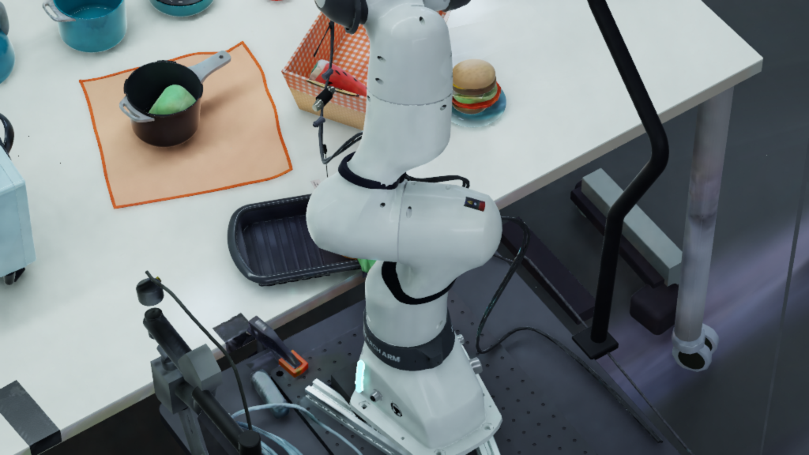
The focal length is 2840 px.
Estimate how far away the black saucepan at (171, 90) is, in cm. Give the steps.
True size ≈ 11.9 cm
Endpoints: (133, 71), (200, 104)
Apparent size = √((200 − 133)² + (104 − 71)²) = 75 px
Depth = focal length × true size / apparent size = 2840 × 11.9 / 75 = 450.6 cm
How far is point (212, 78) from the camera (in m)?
4.417
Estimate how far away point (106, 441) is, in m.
4.940
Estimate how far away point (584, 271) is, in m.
5.192
